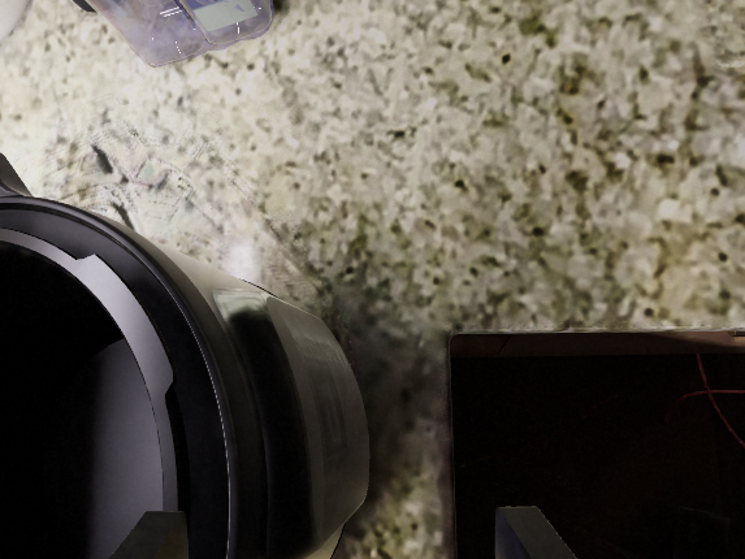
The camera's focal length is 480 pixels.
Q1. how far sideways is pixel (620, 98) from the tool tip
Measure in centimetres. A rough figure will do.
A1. 19 centimetres right, approximately.

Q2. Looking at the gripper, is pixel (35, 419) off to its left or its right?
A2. Left, as far as I can tell.

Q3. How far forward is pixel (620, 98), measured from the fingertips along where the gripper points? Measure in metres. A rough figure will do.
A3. About 0.25 metres, forward only.

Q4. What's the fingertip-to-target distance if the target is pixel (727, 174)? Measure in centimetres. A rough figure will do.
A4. My estimate: 34 centimetres.

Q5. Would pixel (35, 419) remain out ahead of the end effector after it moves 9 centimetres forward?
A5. yes

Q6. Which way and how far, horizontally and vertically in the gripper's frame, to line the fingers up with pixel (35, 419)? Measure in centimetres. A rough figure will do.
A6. It's 21 centimetres left and 4 centimetres down in the gripper's frame.

